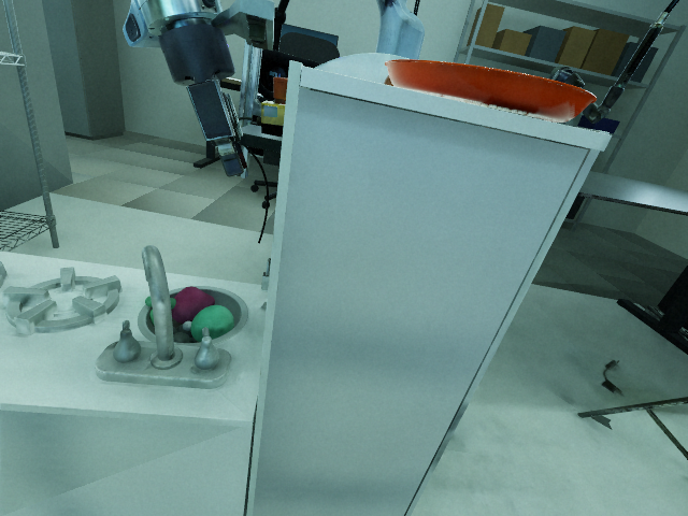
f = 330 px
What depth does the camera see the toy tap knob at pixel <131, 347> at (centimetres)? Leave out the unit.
40.9
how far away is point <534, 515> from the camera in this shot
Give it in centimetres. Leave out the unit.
79.8
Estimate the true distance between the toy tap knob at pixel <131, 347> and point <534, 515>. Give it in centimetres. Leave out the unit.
96.9
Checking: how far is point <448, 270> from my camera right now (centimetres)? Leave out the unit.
31.5
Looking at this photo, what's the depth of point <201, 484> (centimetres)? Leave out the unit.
45.5
